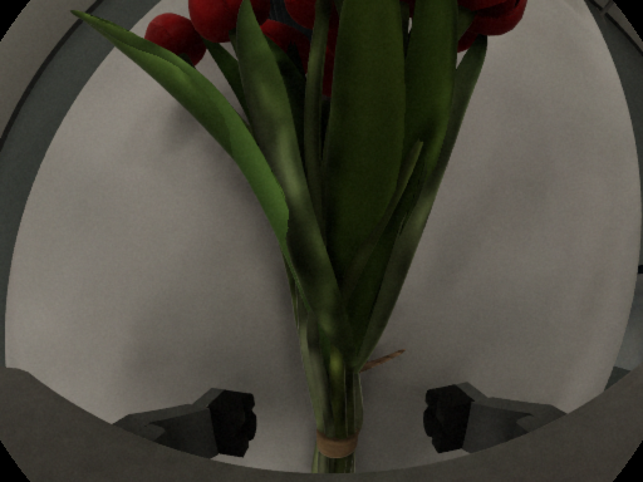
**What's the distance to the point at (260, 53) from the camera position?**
approx. 6.4 centimeters

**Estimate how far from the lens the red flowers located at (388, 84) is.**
approx. 4.6 centimeters

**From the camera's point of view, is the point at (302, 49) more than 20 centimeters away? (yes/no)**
no

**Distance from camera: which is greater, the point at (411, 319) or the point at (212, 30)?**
the point at (411, 319)

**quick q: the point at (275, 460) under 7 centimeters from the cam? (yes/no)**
no

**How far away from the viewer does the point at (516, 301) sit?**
approx. 12.0 centimeters

